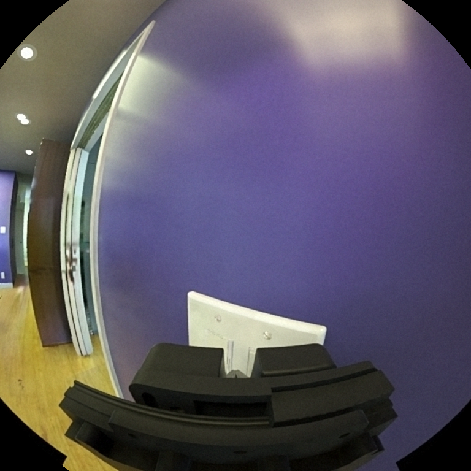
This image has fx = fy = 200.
The arm's lateral step to align the jaws with the surface at (132, 287) is 15.7 centimetres to the left.
Pointing the fingers straight at the surface at (209, 213) calls for a shift of 2.2 centimetres to the left and 11.9 centimetres up.
Lining my fingers up with the surface at (123, 281) takes a sideways move of 18.5 centimetres to the left.
Measured in the wrist cam image, the surface at (123, 281)'s vertical distance from the end effector's aim line is 0.4 centimetres up.
Depth-wise, along the approach, the surface at (132, 287) lies in front of the fingers by 13.8 centimetres.
The approach-axis offset between the TCP and the surface at (123, 281) is 15.9 centimetres.
The approach depth from the fingertips to the surface at (209, 213) is about 6.2 centimetres.
